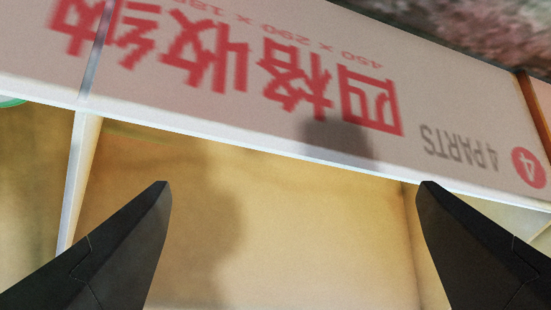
Roughly how far is the spot at (173, 67) from the spot at (285, 264) in the actual scene? A rough figure will do.
20 centimetres
What's the 3D distance the spot at (352, 9) to the spot at (231, 168)? A rough figure will do.
16 centimetres
What's the distance to the spot at (231, 168) from the camera position? A rough figure will do.
35 centimetres
How far does the camera sit from the spot at (352, 9)? A rough figure will do.
28 centimetres
Which of the spot at (368, 78) and the spot at (173, 67) is the camera farther from?
the spot at (368, 78)
Which one is deeper in the image, the spot at (152, 118) or the spot at (285, 264)?
the spot at (285, 264)
What's the z-distance of the spot at (472, 231) from the camera? A rough figure will do.
11 centimetres
Using depth, how far is the spot at (472, 231) from the spot at (152, 118)? A rough figure will do.
13 centimetres
